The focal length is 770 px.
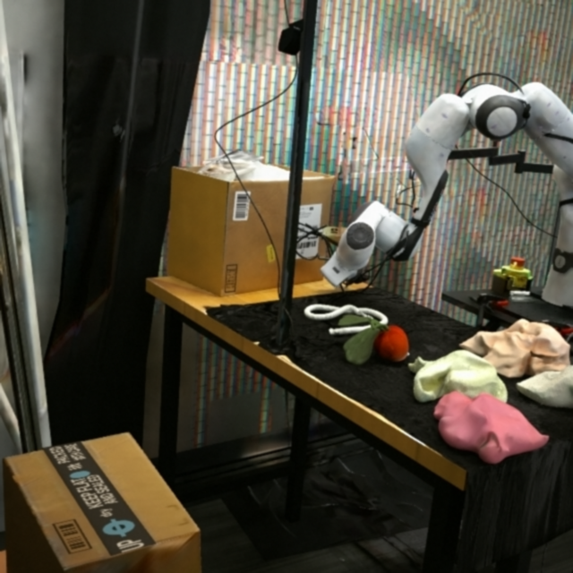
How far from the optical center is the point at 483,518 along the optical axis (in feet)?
4.227

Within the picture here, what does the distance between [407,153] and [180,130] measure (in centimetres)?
77.0

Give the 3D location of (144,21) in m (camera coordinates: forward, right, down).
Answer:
(2.168, -0.397, -0.743)

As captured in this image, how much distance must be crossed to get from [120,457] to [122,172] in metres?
1.092

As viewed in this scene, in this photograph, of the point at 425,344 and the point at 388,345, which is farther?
the point at 425,344

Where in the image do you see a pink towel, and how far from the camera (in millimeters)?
(466, 419), 1307 millimeters

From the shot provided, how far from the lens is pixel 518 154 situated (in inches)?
90.16

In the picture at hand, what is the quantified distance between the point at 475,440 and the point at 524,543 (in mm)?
239

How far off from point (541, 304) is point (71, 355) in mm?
1344

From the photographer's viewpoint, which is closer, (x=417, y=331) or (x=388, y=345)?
(x=388, y=345)

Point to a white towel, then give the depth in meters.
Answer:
(554, 391), 1.498 meters

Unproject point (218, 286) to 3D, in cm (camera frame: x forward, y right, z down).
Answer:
(205.3, -17.9, 0.1)

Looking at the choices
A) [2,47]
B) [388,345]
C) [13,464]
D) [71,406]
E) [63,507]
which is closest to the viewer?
[63,507]

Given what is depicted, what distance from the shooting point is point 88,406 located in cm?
233.2

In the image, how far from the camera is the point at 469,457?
1279mm

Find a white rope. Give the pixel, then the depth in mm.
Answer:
[362,312], 1978 mm

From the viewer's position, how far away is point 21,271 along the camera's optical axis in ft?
6.685

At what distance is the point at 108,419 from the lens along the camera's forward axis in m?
2.407

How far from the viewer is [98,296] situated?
2256mm

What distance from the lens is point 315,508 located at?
2685 millimetres
